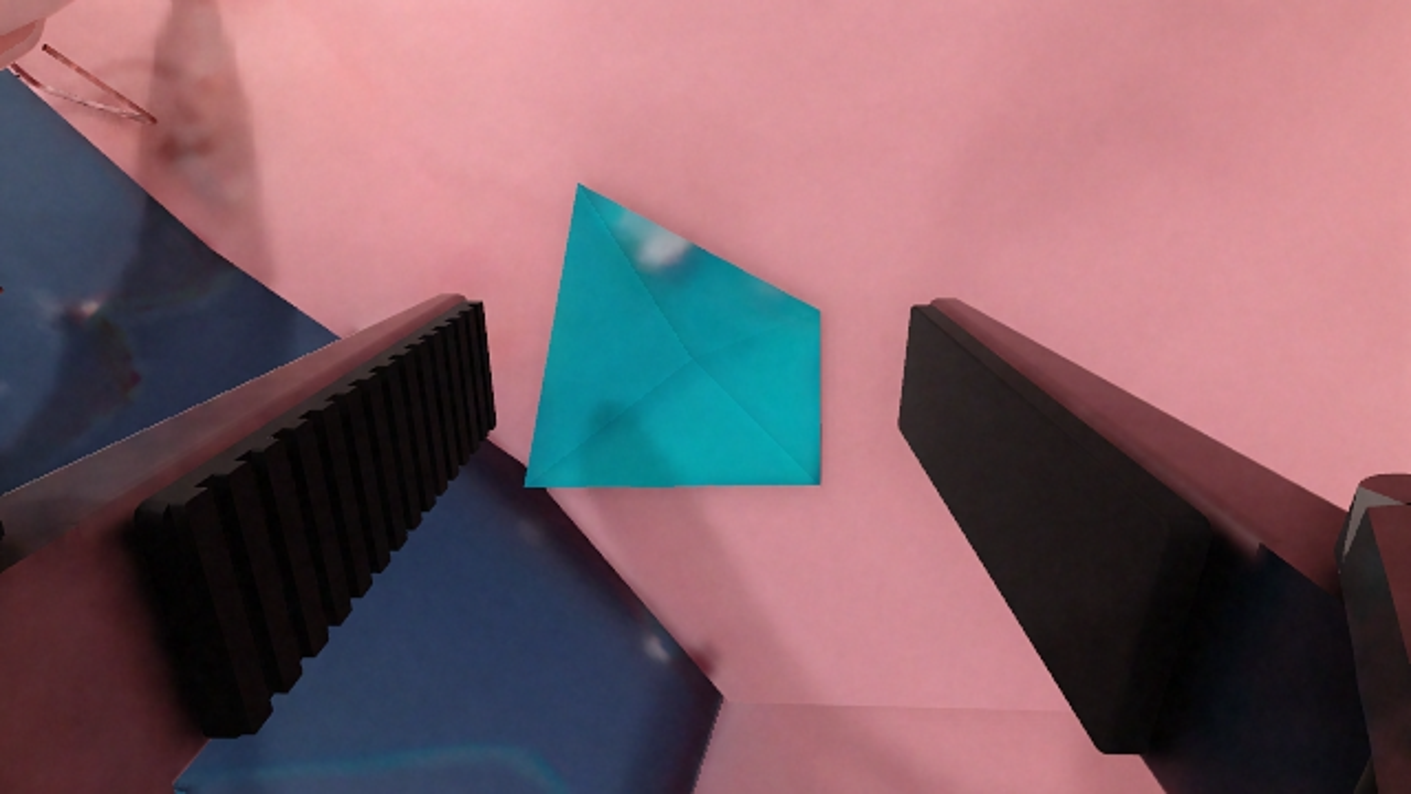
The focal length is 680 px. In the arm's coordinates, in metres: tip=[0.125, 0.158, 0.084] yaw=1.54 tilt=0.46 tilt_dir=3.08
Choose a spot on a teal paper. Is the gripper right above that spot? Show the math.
Teal paper: pixel (728, 404)
Spot straight below the gripper: (699, 369)
Offset right in the picture ≈ 0.006 m
Offset up in the picture ≈ -0.006 m
Picture right, in the arm's axes = (cos(yaw), sin(yaw)) = (cos(1.54), sin(1.54)) = (0.031, 1.000)
Picture up, in the arm's axes = (-sin(yaw), cos(yaw)) = (-1.000, 0.031)
Move = offset right × picture right + offset up × picture up = 0.006 × (0.031, 1.000) + (-0.006) × (-1.000, 0.031) = (0.006, 0.006) m
New position = tip + move = (0.125, 0.158) + (0.006, 0.006) = (0.131, 0.164) m
Length of the move = √(0.006² + 0.006²) = 0.008 m
Lined up (within 0.02 m)? 0.008 < 0.02, so yes
